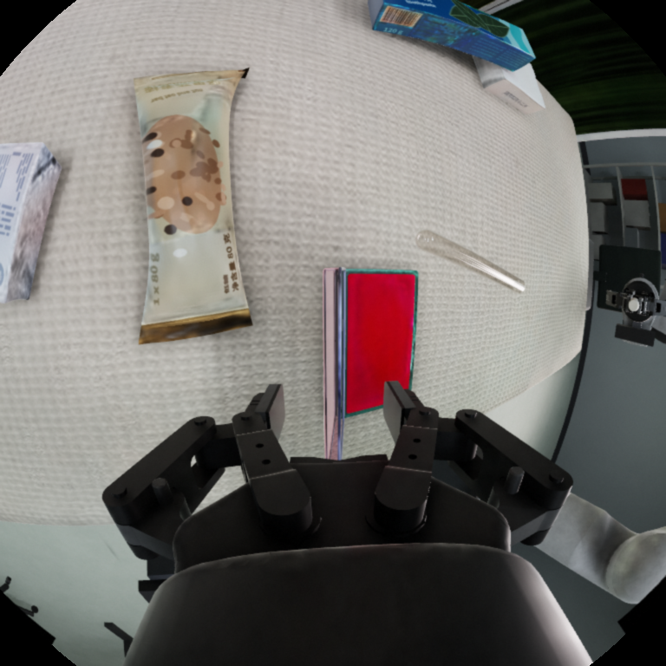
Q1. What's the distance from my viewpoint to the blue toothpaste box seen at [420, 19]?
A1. 154 millimeters

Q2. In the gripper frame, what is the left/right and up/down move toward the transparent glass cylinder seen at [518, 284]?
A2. Right by 231 millimeters / up by 65 millimeters

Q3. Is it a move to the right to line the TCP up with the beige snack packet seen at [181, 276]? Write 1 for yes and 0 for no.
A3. 0

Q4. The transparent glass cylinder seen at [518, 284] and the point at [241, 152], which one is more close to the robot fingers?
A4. The point at [241, 152]

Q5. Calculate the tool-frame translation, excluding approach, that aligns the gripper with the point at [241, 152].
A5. Left by 63 millimeters / up by 156 millimeters

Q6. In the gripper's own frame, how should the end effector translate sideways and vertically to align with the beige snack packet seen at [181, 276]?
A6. Left by 84 millimeters / up by 69 millimeters

